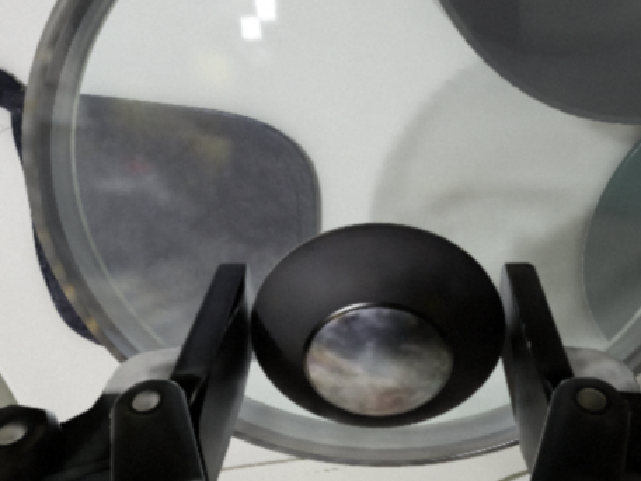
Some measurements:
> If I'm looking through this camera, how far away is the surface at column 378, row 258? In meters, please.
0.115 m
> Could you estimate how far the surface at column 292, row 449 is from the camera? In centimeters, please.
21.2 cm
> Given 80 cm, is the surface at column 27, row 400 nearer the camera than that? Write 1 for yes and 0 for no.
1
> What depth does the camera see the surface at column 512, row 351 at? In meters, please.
0.122 m
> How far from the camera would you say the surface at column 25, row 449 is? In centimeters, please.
9.5 cm
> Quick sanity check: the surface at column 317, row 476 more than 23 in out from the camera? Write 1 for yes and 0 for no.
0
